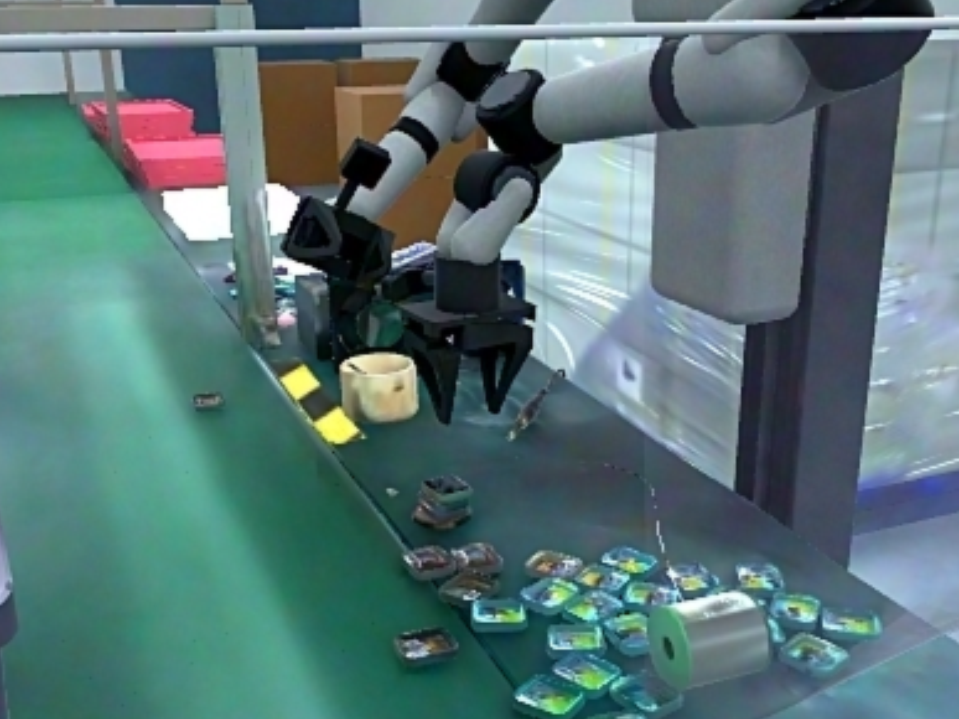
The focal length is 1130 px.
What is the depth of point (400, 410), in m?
1.302
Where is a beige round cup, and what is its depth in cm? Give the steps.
Position in the image: (385, 378)
Opposite edges: (342, 391), (416, 386)
Size in the image = √((416 - 342)² + (391 - 386)²) = 74 px
Real size ≈ 8.4 cm
Depth = focal length × real size / size in the image = 1130 × 8.4 / 74 = 128.3 cm
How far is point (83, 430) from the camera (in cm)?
129.4
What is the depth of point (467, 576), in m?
0.946
